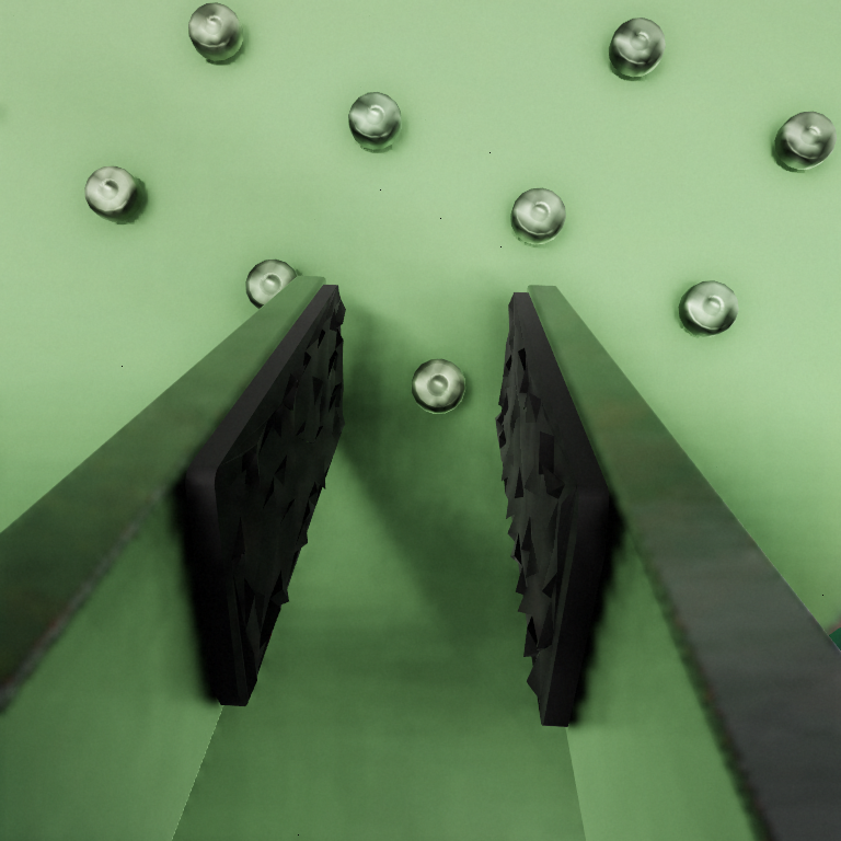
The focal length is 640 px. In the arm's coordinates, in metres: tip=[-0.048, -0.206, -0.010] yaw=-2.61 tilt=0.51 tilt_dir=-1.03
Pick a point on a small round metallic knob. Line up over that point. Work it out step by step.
Small round metallic knob: pixel (438, 376)
Going straight down, the gripper lands at: (424, 371)
Gap right in the picture: about 0.002 m
Gap up in the picture: about -0.001 m
Picture right, in the arm's axes = (cos(yaw), sin(yaw)) = (cos(-2.61), sin(-2.61)) = (-0.862, -0.507)
Picture up, in the arm's axes = (-sin(yaw), cos(yaw)) = (0.507, -0.862)
Move = gap right * picture right + gap up * picture up = 0.002 * (-0.862, -0.507) + (-0.001) * (0.507, -0.862) = (-0.002, 0.000) m
Goal = tip + move = (-0.048, -0.206) + (-0.002, 0.000) = (-0.050, -0.206) m
Distance to move = sqrt((-0.002)^2 + 0.000^2) = 0.002 m
Lined up already (within 0.02 m)? 0.002 < 0.02, so yes
